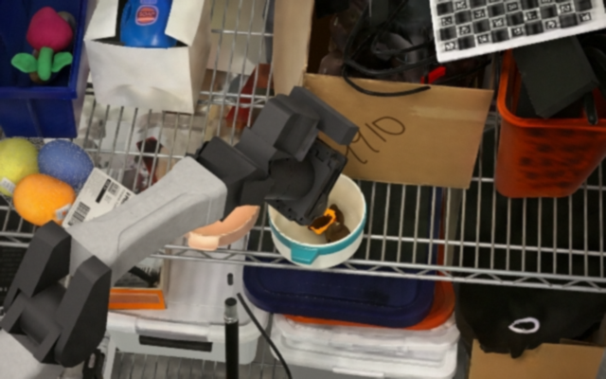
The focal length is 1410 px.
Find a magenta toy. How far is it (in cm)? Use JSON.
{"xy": [55, 37], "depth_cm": 192.0}
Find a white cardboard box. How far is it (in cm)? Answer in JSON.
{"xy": [138, 86], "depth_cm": 192.5}
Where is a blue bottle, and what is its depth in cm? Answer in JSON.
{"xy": [144, 19], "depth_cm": 186.0}
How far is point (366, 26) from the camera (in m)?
1.808
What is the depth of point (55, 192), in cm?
181.0
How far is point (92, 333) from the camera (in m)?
1.445
